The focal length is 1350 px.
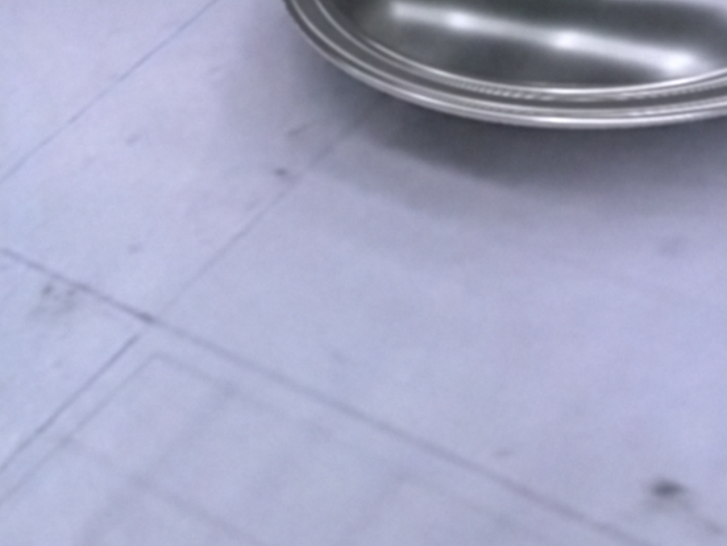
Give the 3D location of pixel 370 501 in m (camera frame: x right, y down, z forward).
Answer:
(0.001, 0.038, 0.225)

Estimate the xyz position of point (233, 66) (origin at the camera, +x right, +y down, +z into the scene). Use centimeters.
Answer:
(-3.1, -4.9, 32.5)

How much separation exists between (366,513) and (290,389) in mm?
33

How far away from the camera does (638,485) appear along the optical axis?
8.63 inches

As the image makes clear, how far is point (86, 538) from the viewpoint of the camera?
0.750 ft

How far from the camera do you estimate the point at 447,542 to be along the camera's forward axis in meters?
0.217

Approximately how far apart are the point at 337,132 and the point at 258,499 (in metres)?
0.100

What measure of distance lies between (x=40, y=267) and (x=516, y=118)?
104 millimetres

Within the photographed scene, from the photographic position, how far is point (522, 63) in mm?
258

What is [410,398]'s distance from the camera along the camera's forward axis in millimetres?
240

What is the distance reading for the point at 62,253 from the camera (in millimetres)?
285

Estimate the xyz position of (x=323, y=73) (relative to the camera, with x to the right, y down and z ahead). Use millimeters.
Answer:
(-9, -46, 317)

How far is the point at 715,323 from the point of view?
24.2 cm

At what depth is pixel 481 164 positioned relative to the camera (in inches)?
11.17

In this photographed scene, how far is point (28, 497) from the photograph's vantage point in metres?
0.237
